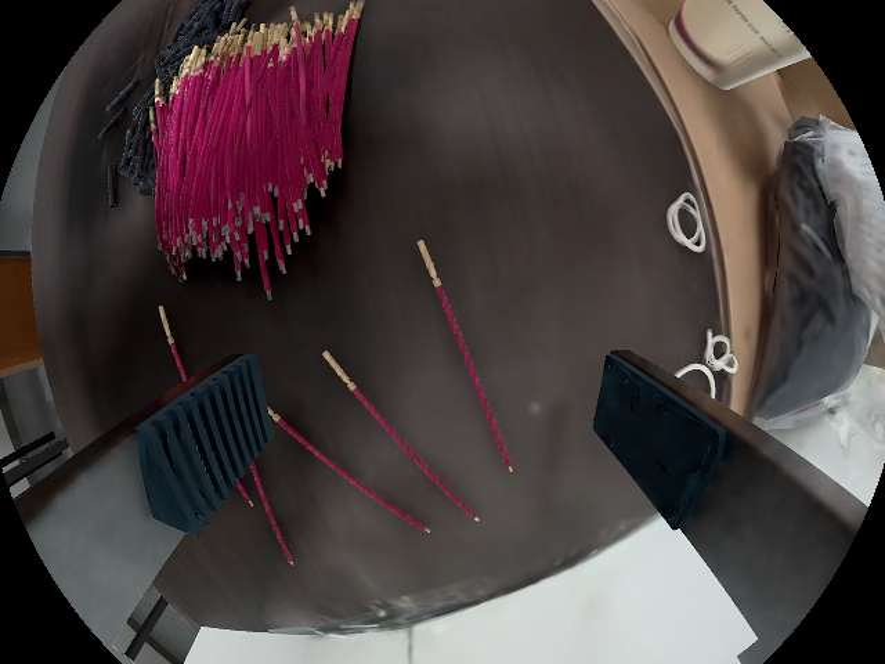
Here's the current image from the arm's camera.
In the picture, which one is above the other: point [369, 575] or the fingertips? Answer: In the picture, the fingertips are above point [369, 575].
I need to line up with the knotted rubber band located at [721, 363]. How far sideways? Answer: It's 14.3 centimetres to the right.
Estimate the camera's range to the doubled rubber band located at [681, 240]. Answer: 10.8 centimetres or so.
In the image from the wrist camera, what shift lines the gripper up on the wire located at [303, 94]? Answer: Translate 4.1 centimetres to the left and 9.0 centimetres up.
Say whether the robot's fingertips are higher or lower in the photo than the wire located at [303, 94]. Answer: In the photo, the robot's fingertips appear lower than the wire located at [303, 94].
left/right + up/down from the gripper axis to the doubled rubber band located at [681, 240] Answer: Aligning the claw with the doubled rubber band located at [681, 240] in the end effector's frame takes 10.9 centimetres to the right and 4.7 centimetres up.
